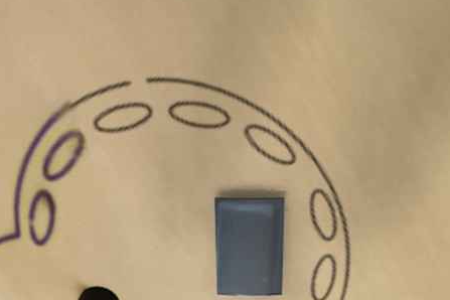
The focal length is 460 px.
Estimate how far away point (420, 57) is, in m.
0.094
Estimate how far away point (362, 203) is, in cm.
10.4
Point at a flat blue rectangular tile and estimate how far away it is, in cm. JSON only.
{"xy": [249, 272], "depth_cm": 10.7}
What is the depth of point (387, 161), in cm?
10.1
